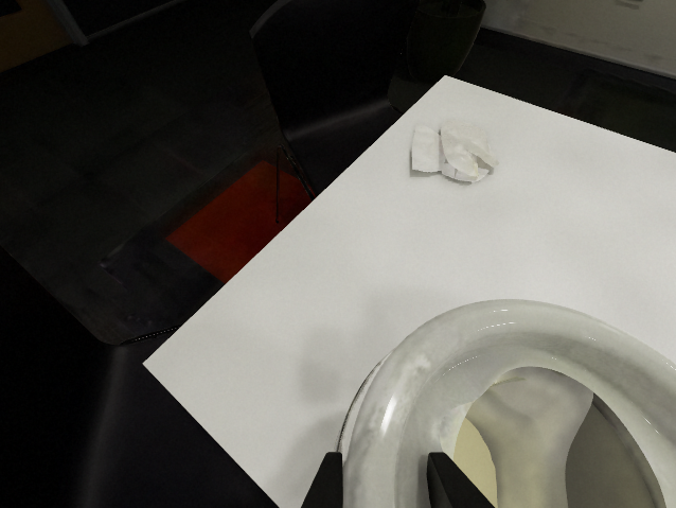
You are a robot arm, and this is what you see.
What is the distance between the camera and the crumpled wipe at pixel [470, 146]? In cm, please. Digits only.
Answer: 50.8
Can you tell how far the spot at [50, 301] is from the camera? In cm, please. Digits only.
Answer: 47.2
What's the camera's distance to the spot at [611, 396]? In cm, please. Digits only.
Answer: 9.1
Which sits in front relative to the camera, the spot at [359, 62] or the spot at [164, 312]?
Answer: spot at [359, 62]
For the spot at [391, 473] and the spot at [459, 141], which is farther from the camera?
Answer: spot at [459, 141]
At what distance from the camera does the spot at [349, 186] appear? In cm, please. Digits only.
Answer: 49.7
